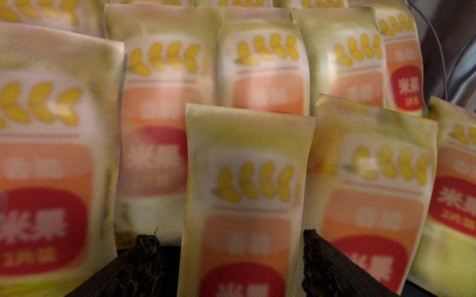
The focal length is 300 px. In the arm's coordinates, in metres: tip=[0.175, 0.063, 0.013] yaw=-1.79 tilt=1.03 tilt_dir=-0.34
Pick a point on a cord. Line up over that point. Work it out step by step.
Cord: pixel (420, 13)
Where the gripper would land: (224, 259)
Error right in the picture ~ 0.126 m
Error up in the picture ~ 0.154 m
Picture right, in the arm's axes = (cos(yaw), sin(yaw)) = (cos(-1.79), sin(-1.79)) = (-0.217, -0.976)
Picture up, in the arm's axes = (-sin(yaw), cos(yaw)) = (0.976, -0.217)
Move = error right * picture right + error up * picture up = 0.126 * (-0.217, -0.976) + 0.154 * (0.976, -0.217) = (0.123, -0.156) m
New position = tip + move = (0.175, 0.063) + (0.123, -0.156) = (0.298, -0.093) m
Distance to move = sqrt(0.123**2 + (-0.156)**2) = 0.199 m
Already lined up (within 0.02 m)? 0.199 >= 0.02, so no
